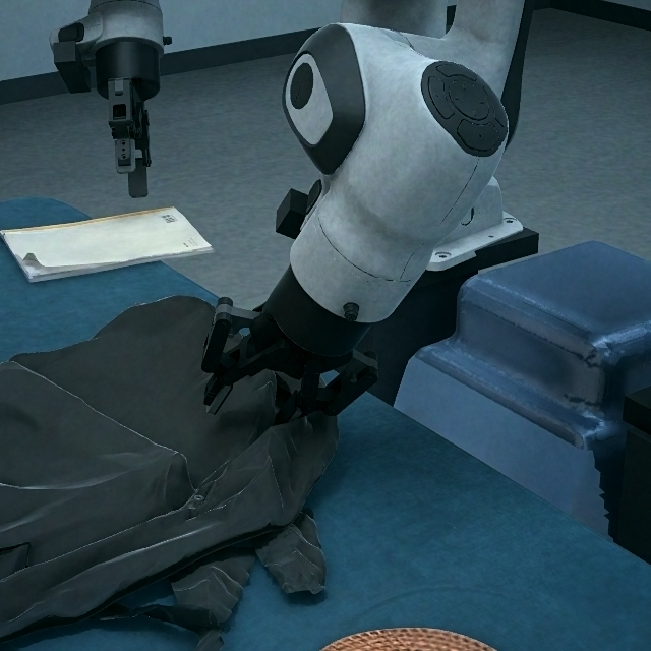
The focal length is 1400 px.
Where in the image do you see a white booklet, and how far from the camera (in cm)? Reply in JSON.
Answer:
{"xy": [60, 256], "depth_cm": 151.7}

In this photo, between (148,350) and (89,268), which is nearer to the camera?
(148,350)

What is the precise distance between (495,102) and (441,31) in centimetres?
52.7

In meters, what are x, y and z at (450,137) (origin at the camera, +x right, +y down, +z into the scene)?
(0.079, -0.119, 0.888)

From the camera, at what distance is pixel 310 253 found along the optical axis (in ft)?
3.198

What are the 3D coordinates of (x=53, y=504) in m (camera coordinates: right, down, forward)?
(-0.201, 0.132, 1.036)

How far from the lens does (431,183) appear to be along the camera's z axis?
0.902 meters

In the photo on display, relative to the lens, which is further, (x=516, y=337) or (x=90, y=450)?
(x=516, y=337)

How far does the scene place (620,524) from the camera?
1.211 m

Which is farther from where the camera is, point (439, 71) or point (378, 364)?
point (378, 364)

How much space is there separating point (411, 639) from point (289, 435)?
9.02 inches

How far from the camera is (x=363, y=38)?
0.959 m

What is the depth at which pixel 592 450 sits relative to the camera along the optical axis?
4.141 ft

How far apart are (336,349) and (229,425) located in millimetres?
145

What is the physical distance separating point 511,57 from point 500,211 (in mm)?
530

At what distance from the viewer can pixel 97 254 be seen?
152.6 cm

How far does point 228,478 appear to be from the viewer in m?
1.034

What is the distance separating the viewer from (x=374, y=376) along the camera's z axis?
1.073 metres
